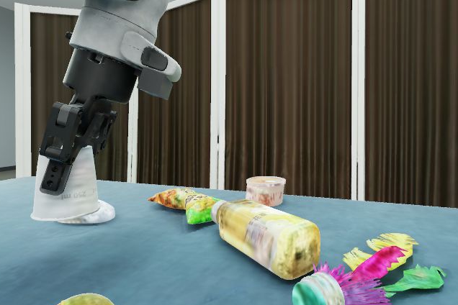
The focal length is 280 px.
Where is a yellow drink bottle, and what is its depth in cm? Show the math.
Position in the image: (272, 239)
Opposite edges: (258, 263), (277, 210)
Apparent span = √((277 - 258)² + (263 - 210)²) = 56 px
Actual span ≈ 6.7 cm
Distance from the camera = focal length × actual span / apparent span = 280 × 6.7 / 56 = 33.5 cm
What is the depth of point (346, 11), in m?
1.10
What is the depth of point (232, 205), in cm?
40.2
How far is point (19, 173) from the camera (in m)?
1.29
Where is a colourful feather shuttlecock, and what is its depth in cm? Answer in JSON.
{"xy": [313, 303], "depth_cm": 23.4}
